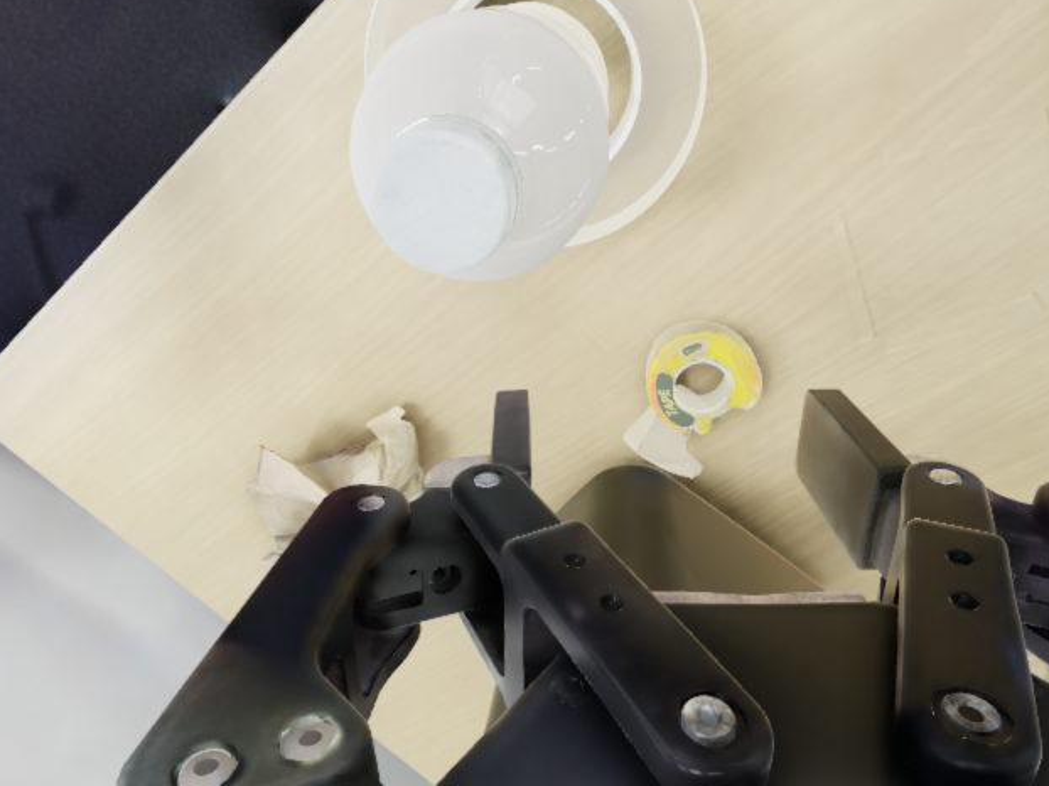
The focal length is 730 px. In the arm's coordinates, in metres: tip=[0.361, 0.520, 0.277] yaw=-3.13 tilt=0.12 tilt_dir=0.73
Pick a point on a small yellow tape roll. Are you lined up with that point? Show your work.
Small yellow tape roll: at (747, 385)
Going straight down, the gripper lands at: (635, 214)
Gap right in the image ~ 0.057 m
Gap up in the image ~ -0.076 m
Image right, in the arm's axes = (cos(yaw), sin(yaw)) = (cos(-3.13), sin(-3.13)) = (-1.000, -0.012)
Image up, in the arm's axes = (-sin(yaw), cos(yaw)) = (0.012, -1.000)
Move = gap right * image right + gap up * image up = 0.057 * (-1.000, -0.012) + (-0.076) * (0.012, -1.000) = (-0.058, 0.075) m
Goal = tip + move = (0.361, 0.520) + (-0.058, 0.075) = (0.303, 0.595) m
Distance to move = sqrt((-0.058)**2 + 0.075**2) = 0.095 m
Lined up (within 0.02 m)? 0.095 >= 0.02, so no
